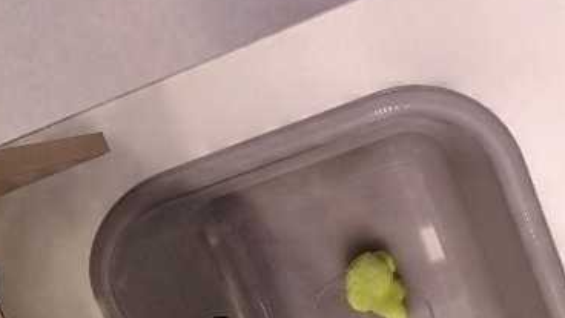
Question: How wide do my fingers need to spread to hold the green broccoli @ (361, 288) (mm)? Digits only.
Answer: 31

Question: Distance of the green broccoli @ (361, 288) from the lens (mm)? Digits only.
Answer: 233

